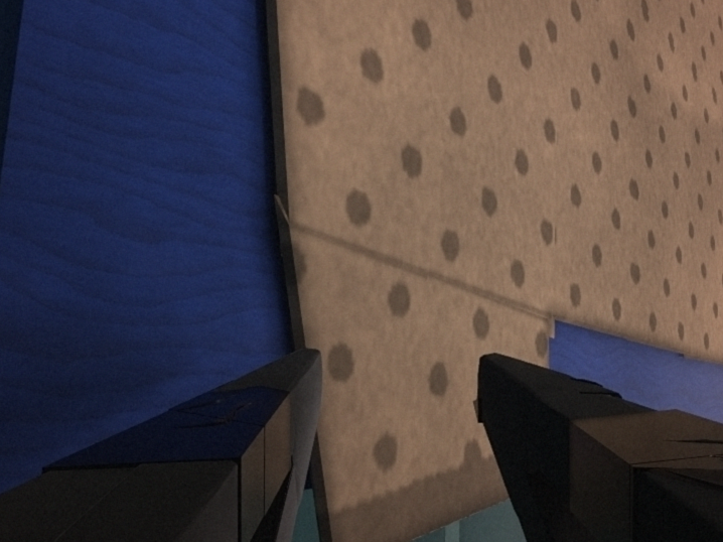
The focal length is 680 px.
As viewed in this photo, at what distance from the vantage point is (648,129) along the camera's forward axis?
0.31 meters

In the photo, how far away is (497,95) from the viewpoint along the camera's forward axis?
21.0 cm

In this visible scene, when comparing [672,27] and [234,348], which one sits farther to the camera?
[672,27]

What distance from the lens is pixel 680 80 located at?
1.143 ft

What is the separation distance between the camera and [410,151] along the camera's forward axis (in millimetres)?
175

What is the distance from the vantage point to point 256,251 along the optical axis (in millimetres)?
141

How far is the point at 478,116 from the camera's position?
20.1cm

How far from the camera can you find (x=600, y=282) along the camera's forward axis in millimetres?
256

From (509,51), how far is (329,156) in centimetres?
9.5

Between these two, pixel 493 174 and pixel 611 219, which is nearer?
pixel 493 174

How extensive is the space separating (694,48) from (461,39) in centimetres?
23.9

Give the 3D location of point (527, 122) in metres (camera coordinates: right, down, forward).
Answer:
(0.054, -0.049, 0.223)

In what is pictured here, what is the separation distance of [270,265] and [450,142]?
0.07 m

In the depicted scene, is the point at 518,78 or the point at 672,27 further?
the point at 672,27

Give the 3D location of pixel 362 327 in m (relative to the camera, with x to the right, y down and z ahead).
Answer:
(0.000, 0.013, 0.156)

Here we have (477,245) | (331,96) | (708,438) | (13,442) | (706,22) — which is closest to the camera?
(708,438)

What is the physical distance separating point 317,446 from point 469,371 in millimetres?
59

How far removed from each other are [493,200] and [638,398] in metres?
0.14

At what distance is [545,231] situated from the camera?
22.6 centimetres

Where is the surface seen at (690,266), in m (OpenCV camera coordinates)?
(0.162, -0.002, 0.336)

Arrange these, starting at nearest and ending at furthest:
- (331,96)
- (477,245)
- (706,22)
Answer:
1. (331,96)
2. (477,245)
3. (706,22)

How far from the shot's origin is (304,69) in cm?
14.9

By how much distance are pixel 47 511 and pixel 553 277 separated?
0.629 ft
